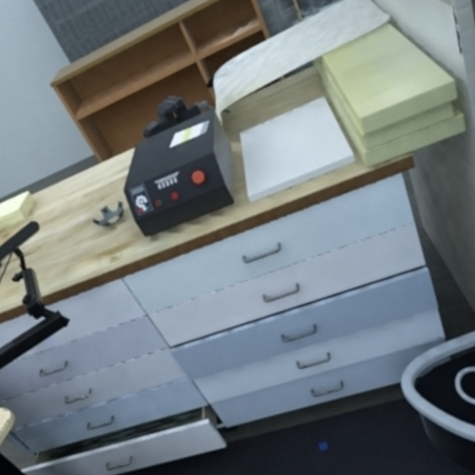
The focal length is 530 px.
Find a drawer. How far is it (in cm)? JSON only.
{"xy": [39, 436], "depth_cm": 191.9}
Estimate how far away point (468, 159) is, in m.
1.28
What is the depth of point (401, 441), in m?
1.66
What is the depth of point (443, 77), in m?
1.12
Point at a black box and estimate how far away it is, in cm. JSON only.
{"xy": [200, 153], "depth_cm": 137.0}
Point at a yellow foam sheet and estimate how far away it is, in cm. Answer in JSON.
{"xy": [392, 83], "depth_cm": 120.1}
